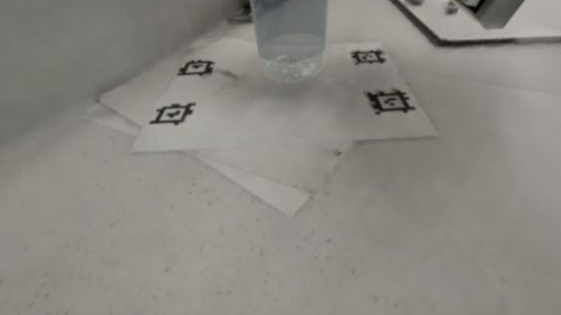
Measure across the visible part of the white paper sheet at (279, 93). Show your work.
True size ~ 27.7 cm
Opposite edges: (158, 100), (408, 87)
Size in the image = sqrt((408 - 158)**2 + (100 - 87)**2) = 250 px
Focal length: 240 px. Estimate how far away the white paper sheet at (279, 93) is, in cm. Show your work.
Distance from the camera = focal length * true size / size in the image = 240 * 27.7 / 250 = 26.6 cm
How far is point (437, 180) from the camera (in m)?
0.182
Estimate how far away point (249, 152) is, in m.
0.210
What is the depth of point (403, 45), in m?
0.334
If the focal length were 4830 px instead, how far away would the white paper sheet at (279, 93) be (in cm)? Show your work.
Distance from the camera = focal length * true size / size in the image = 4830 * 27.7 / 250 = 535.2 cm
